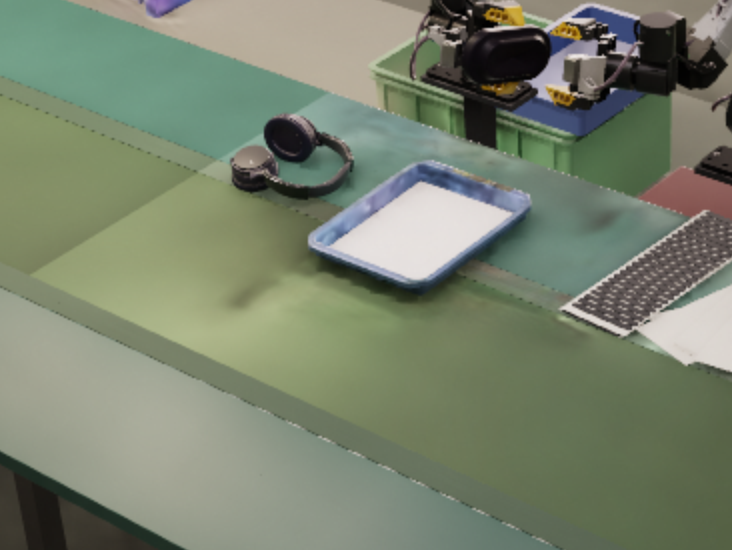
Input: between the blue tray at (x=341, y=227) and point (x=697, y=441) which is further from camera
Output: the blue tray at (x=341, y=227)
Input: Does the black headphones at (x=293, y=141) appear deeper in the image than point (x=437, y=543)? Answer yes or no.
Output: yes
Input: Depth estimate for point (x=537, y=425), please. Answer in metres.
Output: approximately 3.20 m
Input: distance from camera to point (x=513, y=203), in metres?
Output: approximately 3.69 m
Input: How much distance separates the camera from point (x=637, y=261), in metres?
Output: approximately 3.53 m
